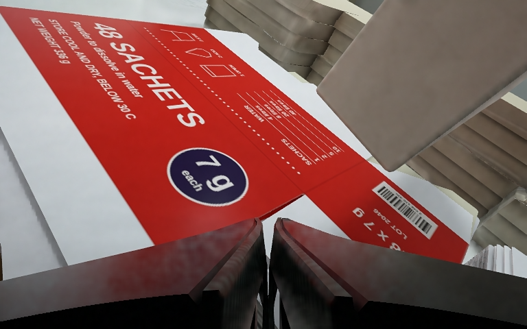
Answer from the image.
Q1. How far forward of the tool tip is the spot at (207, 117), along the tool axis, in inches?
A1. 5.1 inches.

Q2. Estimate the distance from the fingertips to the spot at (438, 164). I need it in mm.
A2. 419 millimeters.

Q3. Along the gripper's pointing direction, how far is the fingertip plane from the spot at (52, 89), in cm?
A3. 9.7 centimeters.

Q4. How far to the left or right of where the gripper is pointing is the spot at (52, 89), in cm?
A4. Left 11.3 centimeters.

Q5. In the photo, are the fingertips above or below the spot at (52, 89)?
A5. Below.

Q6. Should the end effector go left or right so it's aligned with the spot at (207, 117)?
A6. Left.

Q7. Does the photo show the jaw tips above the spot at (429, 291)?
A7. Yes.

